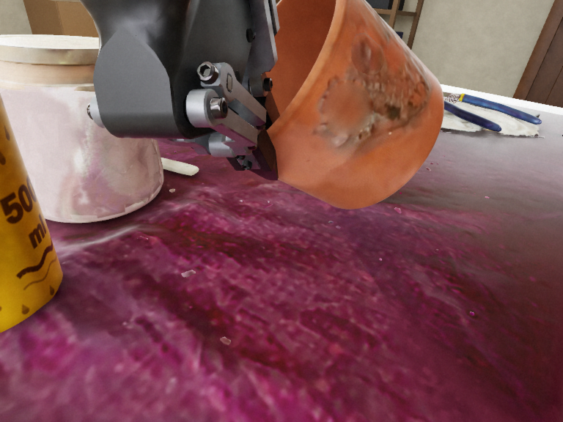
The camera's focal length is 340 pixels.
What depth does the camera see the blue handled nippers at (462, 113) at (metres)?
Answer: 0.534 m.
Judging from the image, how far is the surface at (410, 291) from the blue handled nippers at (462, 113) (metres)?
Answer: 0.430 m.
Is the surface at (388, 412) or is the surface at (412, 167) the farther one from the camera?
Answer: The surface at (412, 167).
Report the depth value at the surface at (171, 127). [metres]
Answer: 0.088 m.
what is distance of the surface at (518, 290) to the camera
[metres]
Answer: 0.226 m.
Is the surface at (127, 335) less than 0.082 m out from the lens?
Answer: No.
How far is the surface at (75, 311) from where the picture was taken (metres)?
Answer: 0.174 m.
